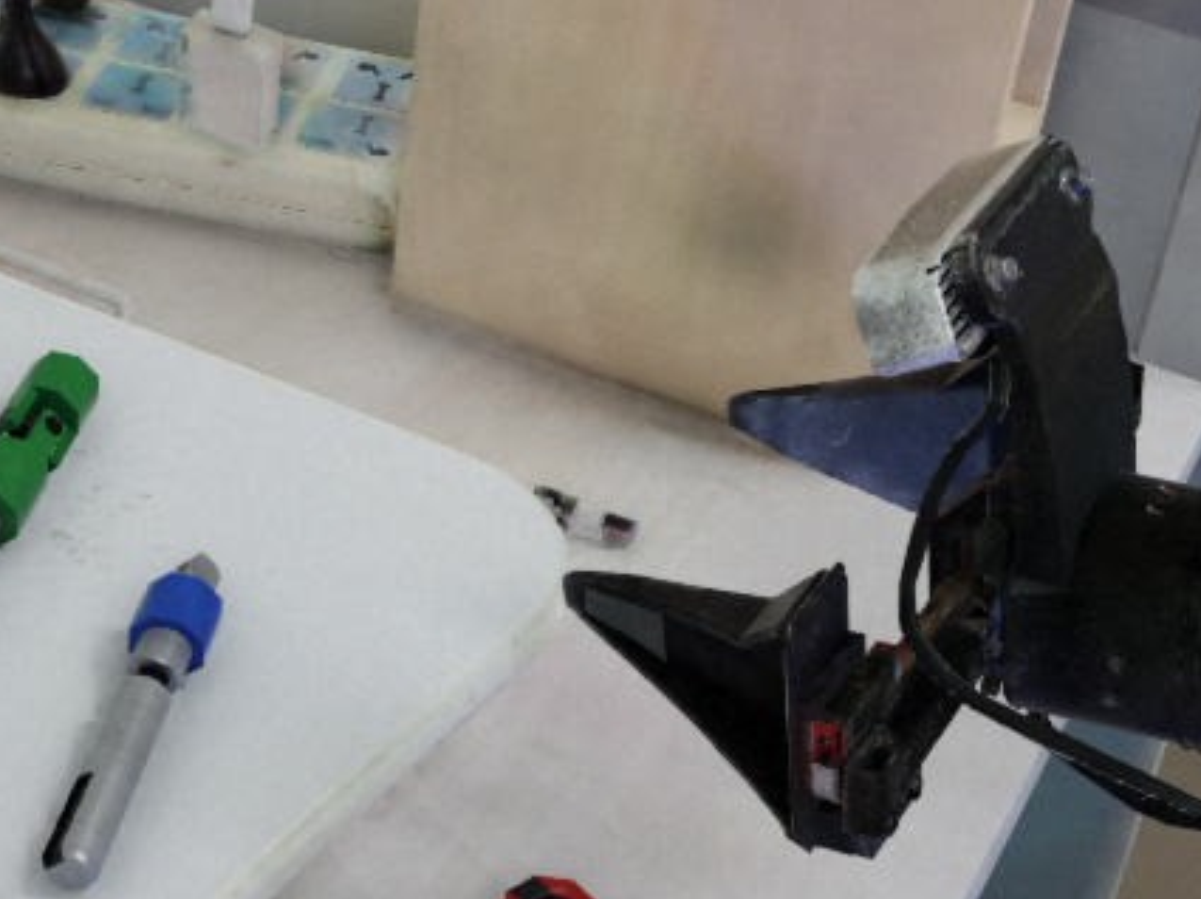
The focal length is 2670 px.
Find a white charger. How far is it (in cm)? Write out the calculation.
Position in the image: (230, 97)
Edge pixels: (178, 74), (279, 83)
Size in pixels = sqrt((279 - 178)**2 + (83 - 74)**2) = 101 px
Actual size ~ 3.6 cm
Depth = focal length * actual size / size in pixels = 2670 * 3.6 / 101 = 95.2 cm
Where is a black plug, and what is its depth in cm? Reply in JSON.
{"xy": [21, 60], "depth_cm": 96.0}
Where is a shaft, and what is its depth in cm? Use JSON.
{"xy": [154, 671], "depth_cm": 66.8}
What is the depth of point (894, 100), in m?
0.818
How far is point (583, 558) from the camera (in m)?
0.838
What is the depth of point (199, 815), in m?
0.649
